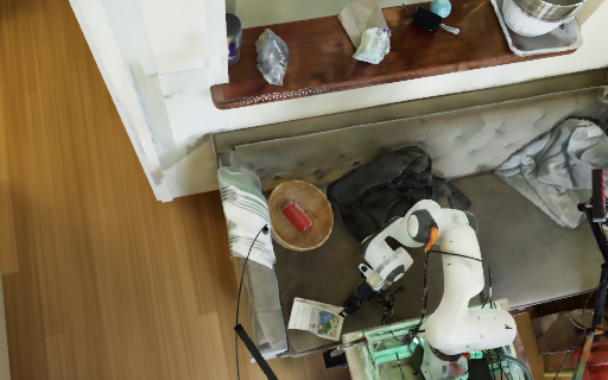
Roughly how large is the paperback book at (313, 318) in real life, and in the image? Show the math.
Physical size ≈ 19.5 cm
Edges: (291, 313), (341, 324)
Size in pixels = √((341 − 291)² + (324 − 313)²) = 51 px
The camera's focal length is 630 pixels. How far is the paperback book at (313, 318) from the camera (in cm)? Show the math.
Depth = focal length × physical size ÷ size in pixels = 630 × 19.5 ÷ 51 = 240.9 cm
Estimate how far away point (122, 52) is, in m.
1.721
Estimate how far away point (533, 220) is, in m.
2.640
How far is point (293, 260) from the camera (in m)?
2.476
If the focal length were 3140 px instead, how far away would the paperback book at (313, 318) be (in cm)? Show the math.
Depth = focal length × physical size ÷ size in pixels = 3140 × 19.5 ÷ 51 = 1200.6 cm
